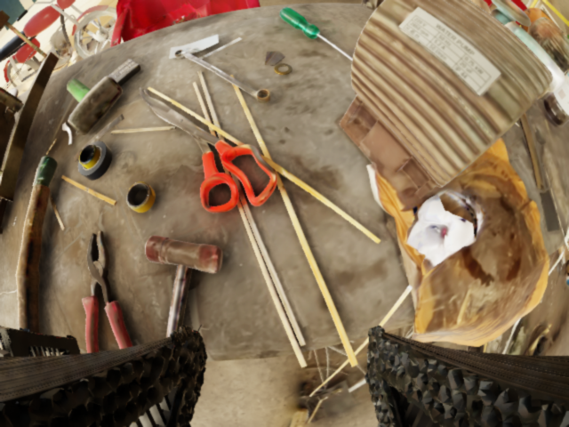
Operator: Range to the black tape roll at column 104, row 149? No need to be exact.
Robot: 11 in
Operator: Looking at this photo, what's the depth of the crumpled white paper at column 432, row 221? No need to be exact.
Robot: 9 in
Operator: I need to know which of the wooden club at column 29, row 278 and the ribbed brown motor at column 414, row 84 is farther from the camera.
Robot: The wooden club
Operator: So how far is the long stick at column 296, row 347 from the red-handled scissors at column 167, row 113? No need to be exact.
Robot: 13 in
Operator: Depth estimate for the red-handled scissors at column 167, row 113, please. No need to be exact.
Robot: 13 in
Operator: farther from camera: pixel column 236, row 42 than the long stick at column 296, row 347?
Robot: Yes
